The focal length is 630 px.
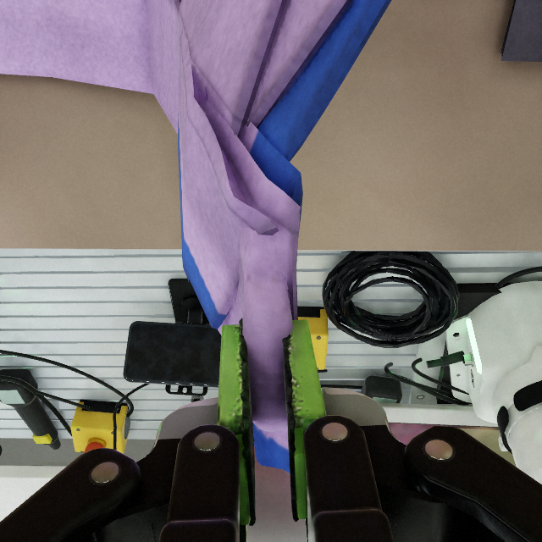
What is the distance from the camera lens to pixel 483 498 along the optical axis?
0.10 m

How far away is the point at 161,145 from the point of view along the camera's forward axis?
49.6 centimetres

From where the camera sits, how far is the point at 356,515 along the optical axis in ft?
0.32

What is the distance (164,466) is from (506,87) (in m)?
0.42

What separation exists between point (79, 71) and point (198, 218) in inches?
11.48

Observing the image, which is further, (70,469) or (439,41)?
(439,41)

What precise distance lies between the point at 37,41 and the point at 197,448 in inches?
15.71

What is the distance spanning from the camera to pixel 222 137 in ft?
0.59

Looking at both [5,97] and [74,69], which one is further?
[5,97]

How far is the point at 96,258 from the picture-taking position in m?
0.77

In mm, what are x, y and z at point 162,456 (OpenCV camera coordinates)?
(-21, 36, 123)

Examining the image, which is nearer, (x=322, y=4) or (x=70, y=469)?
(x=70, y=469)

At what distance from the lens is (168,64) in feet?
1.20

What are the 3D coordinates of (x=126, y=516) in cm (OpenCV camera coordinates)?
(-2.6, 4.4, 11.2)

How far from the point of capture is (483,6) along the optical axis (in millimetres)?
418

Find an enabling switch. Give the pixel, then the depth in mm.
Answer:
(34, 417), 935 mm

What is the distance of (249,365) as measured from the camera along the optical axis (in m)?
0.15

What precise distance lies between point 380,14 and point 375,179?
367mm
